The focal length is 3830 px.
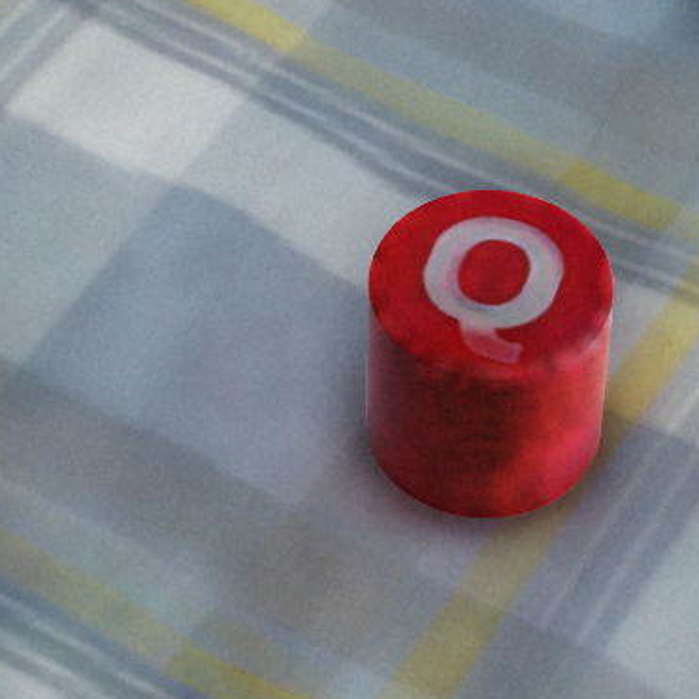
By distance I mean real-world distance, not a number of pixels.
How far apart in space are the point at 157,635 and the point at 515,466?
4.8 centimetres

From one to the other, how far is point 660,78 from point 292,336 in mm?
66

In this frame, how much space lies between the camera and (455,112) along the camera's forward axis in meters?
0.51

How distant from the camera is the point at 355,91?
516mm

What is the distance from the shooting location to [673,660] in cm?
45.8

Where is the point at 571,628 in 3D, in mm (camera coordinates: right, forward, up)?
(27, 460, -34)

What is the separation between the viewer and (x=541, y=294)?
45.6 centimetres

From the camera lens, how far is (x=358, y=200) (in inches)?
19.85

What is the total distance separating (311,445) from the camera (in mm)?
479

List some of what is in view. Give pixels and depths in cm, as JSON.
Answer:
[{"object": "red cylinder", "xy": [466, 389], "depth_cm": 45.0}]

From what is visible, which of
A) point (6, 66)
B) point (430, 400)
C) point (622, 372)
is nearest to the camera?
point (430, 400)

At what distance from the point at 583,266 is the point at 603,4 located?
77mm

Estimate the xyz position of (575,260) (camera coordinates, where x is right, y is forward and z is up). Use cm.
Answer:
(2.7, 45.9, 1.1)

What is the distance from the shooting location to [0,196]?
0.50 meters

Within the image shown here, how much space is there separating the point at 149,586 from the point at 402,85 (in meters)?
0.09

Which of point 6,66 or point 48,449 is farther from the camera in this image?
point 6,66

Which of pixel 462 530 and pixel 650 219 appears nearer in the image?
pixel 462 530

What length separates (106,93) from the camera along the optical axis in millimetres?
515
